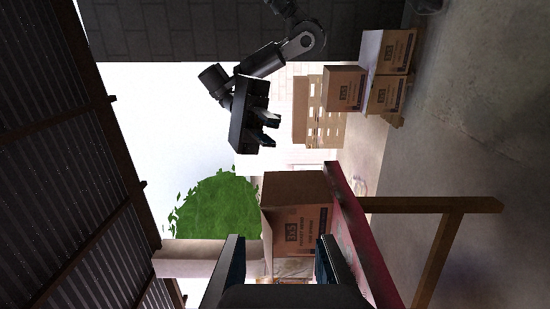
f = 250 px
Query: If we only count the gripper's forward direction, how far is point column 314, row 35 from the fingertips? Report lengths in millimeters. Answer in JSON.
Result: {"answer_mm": 358}
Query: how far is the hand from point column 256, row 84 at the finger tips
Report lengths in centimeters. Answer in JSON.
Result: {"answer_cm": 35.9}
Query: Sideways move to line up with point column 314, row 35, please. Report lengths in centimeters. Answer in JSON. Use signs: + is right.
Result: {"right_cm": 6.7}
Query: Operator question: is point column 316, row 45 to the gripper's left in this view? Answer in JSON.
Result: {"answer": false}
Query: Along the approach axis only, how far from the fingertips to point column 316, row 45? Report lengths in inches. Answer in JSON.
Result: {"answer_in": 14.3}
